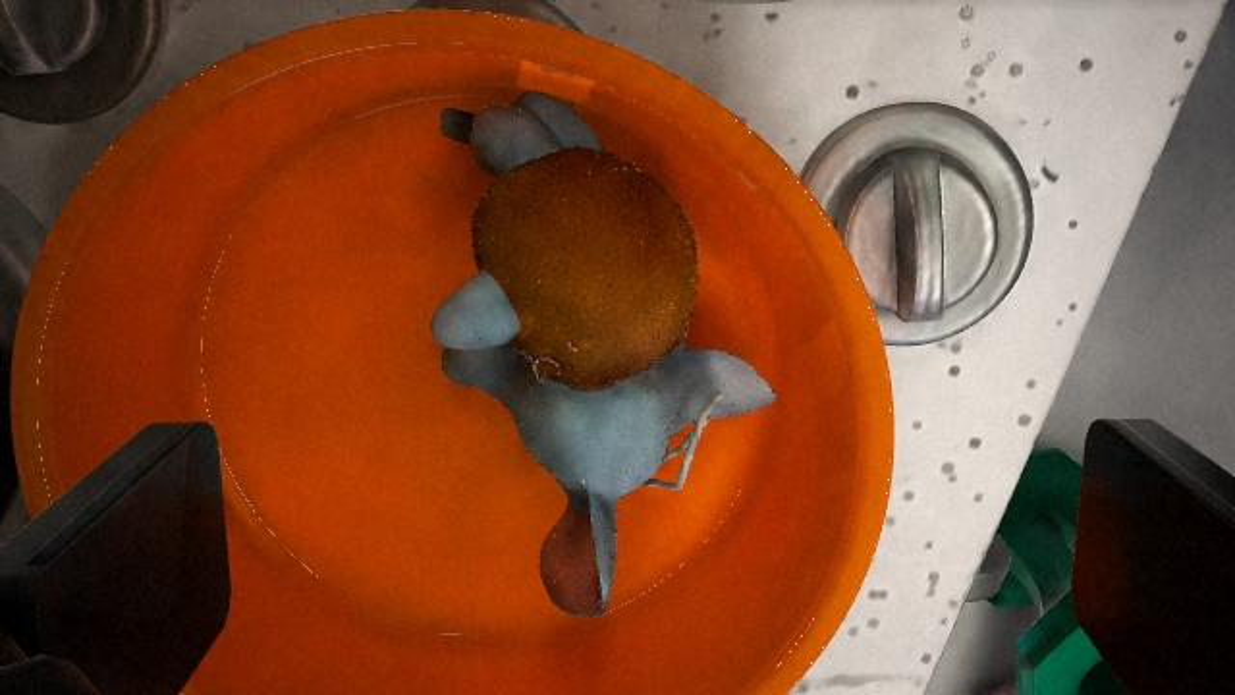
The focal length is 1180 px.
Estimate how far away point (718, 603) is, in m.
0.253
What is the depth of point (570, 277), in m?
0.199
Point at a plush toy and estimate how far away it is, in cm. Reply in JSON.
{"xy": [603, 352], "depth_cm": 20.4}
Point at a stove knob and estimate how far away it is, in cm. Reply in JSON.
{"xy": [938, 228], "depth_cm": 24.0}
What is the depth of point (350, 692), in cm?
25.6
